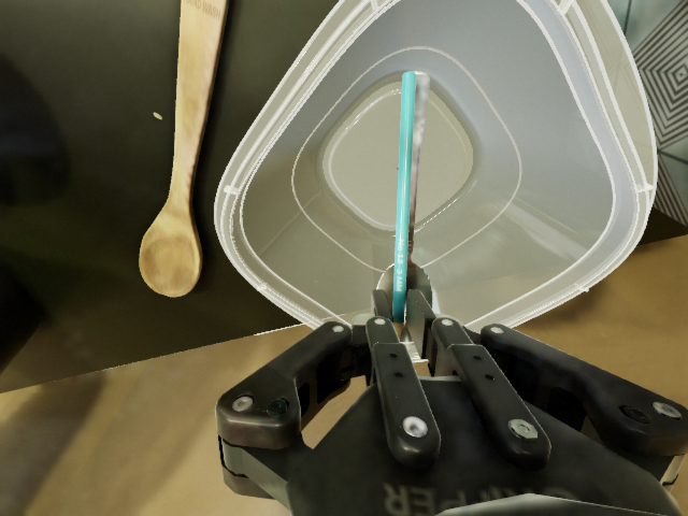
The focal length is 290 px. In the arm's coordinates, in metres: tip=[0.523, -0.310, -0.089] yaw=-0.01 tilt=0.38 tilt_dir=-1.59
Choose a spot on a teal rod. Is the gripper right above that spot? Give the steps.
Teal rod: pixel (406, 98)
Spot straight below the gripper: (393, 300)
Error right in the picture ≈ 0.001 m
Error up in the picture ≈ 0.099 m
Picture right, in the arm's axes = (cos(yaw), sin(yaw)) = (cos(-0.01), sin(-0.01)) = (1.000, -0.010)
Picture up, in the arm's axes = (-sin(yaw), cos(yaw)) = (0.010, 1.000)
Move = error right × picture right + error up × picture up = 0.001 × (1.000, -0.010) + 0.099 × (0.010, 1.000) = (0.002, 0.099) m
Target = tip + move = (0.523, -0.310) + (0.002, 0.099) = (0.525, -0.211) m
Distance to move = √(0.002² + 0.099²) = 0.099 m
Lined up (within 0.02 m)? 0.099 ≥ 0.02, so no
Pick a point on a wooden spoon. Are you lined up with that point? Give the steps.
Wooden spoon: pixel (161, 246)
Spot straight below the gripper: (393, 300)
Error right in the picture ≈ -0.176 m
Error up in the picture ≈ -0.011 m (measured in the arm's xy plane; from this camera angle, the point appears above the landing spot)
Picture right, in the arm's axes = (cos(yaw), sin(yaw)) = (cos(-0.01), sin(-0.01)) = (1.000, -0.010)
Picture up, in the arm's axes = (-sin(yaw), cos(yaw)) = (0.010, 1.000)
Move = error right × picture right + error up × picture up = -0.176 × (1.000, -0.010) + (-0.011) × (0.010, 1.000) = (-0.176, -0.009) m
Target = tip + move = (0.523, -0.310) + (-0.176, -0.009) = (0.347, -0.319) m
Distance to move = √((-0.176)² + (-0.009)²) = 0.176 m
Lined up (within 0.02 m)? 0.176 ≥ 0.02, so no
